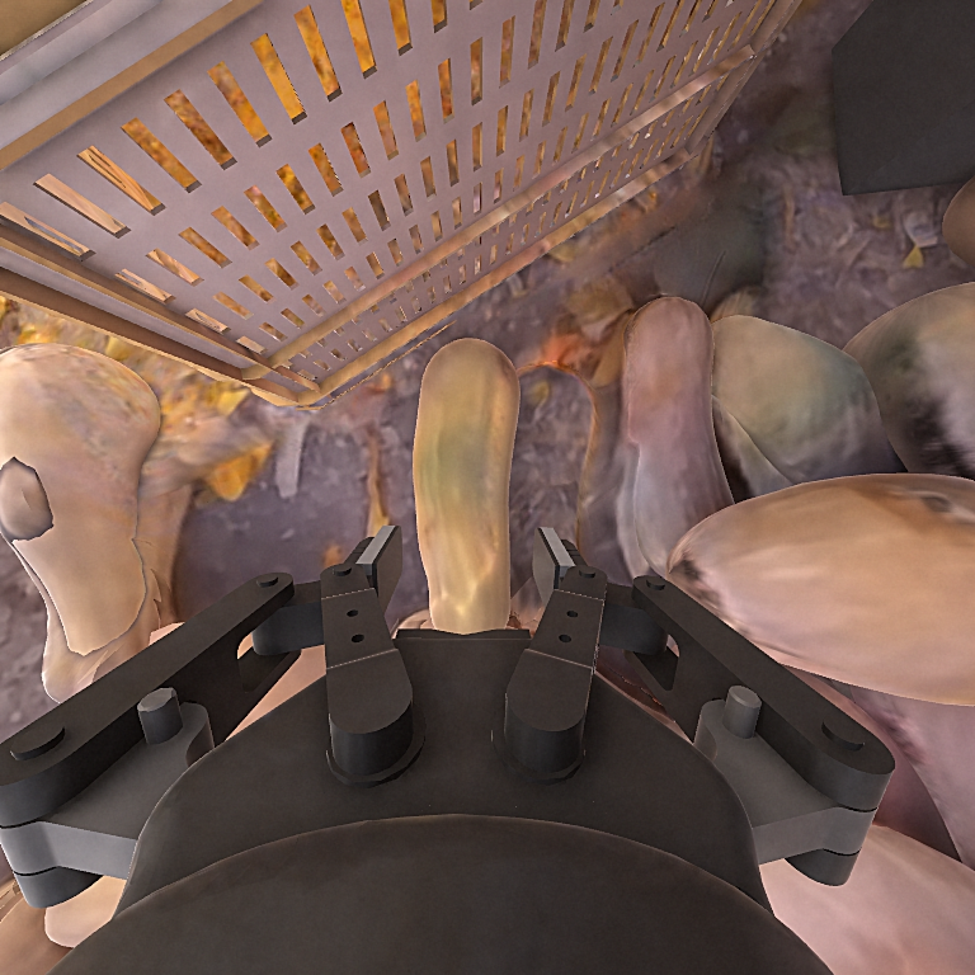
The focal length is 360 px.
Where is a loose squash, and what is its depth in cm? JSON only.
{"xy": [678, 401], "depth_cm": 31.1}
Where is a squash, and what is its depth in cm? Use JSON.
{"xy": [458, 510], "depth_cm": 28.3}
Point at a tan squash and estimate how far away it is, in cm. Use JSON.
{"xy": [50, 414], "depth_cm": 26.0}
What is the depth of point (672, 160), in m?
0.338
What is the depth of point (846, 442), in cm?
28.3
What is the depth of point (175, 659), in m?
0.071
